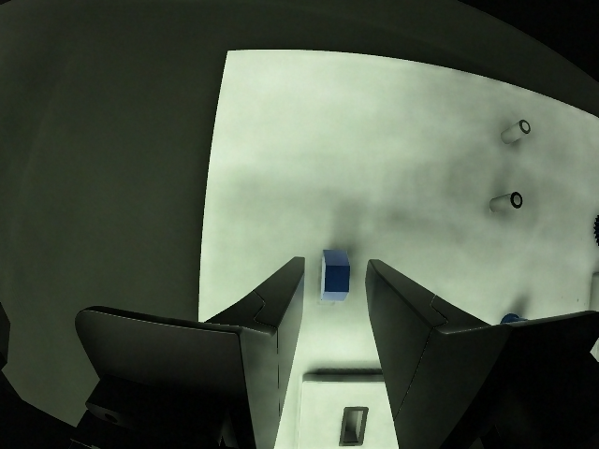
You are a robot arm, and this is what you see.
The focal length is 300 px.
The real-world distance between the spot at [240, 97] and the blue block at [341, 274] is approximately 98 mm.
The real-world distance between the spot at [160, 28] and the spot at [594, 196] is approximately 304 mm.
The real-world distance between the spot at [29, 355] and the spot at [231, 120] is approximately 212 mm.
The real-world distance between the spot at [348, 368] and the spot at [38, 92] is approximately 277 mm.
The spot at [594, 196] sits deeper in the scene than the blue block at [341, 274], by 24 mm.
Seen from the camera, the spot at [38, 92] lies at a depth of 153 mm.
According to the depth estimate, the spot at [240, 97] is 139 mm from the camera.
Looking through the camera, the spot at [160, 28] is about 152 mm away.
